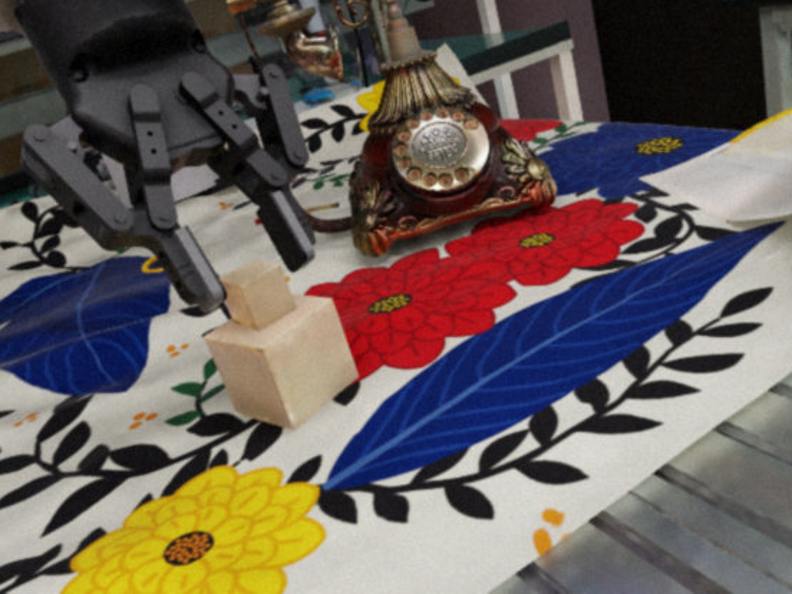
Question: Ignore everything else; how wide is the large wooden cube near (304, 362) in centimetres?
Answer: 8.1 centimetres.

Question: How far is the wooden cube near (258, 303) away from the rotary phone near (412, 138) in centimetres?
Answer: 24.5 centimetres.

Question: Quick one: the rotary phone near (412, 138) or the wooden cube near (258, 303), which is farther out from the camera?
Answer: The rotary phone.

